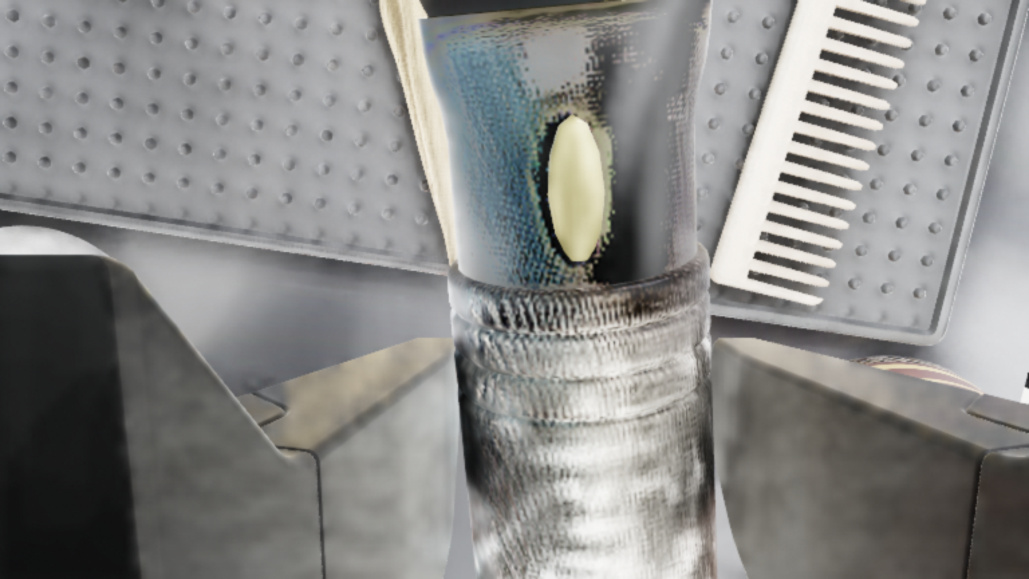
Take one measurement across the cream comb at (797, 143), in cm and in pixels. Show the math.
Real size ≈ 2.8 cm
Edges: (755, 130), (868, 167)
Size in pixels = sqrt((868 - 755)^2 + (167 - 130)^2) = 119 px
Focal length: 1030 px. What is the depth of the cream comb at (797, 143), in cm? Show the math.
Depth = focal length * real size / size in pixels = 1030 * 2.8 / 119 = 24.2 cm
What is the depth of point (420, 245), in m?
0.247
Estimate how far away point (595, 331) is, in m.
0.087
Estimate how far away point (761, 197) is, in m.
0.239
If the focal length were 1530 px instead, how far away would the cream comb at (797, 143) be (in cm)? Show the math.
Depth = focal length * real size / size in pixels = 1530 * 2.8 / 119 = 36.0 cm
